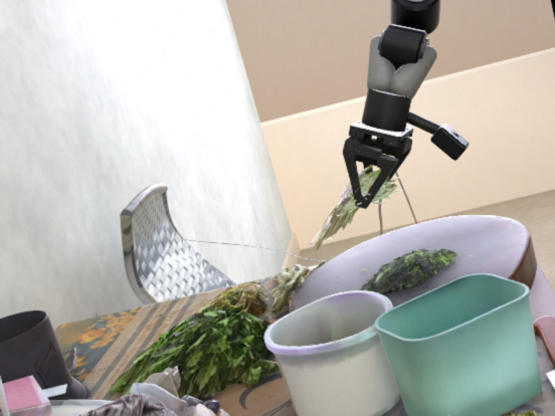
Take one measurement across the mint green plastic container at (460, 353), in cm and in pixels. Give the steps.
Actual size ~ 15.3 cm
Endpoints: (395, 378), (533, 326)
Apparent size = sqrt((533 - 395)**2 + (378 - 326)**2) = 147 px
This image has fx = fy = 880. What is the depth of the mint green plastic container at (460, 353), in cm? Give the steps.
Depth = focal length * actual size / apparent size = 880 * 15.3 / 147 = 91.6 cm
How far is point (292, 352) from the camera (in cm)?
94.6
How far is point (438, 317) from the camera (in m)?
0.973
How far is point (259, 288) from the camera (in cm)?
140.2
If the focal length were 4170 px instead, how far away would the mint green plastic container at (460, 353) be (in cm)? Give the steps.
Depth = focal length * actual size / apparent size = 4170 * 15.3 / 147 = 434.0 cm
